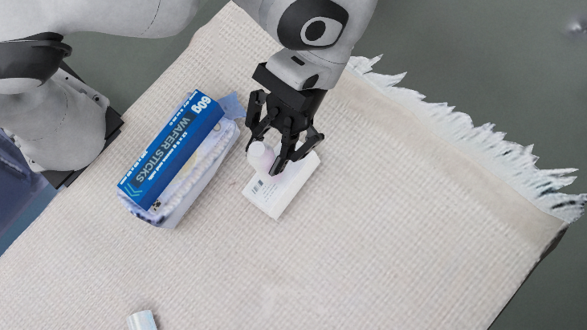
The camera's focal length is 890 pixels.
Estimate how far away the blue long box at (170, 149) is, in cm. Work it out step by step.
Real size ≈ 20.7 cm
Endpoints: (131, 199), (211, 98)
Apparent size = √((211 − 131)² + (199 − 98)²) = 129 px
Distance = focal length × real size ÷ apparent size = 890 × 20.7 ÷ 129 = 142.8 cm
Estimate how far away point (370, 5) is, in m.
1.254
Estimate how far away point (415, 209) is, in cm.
145.6
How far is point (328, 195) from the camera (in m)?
1.494
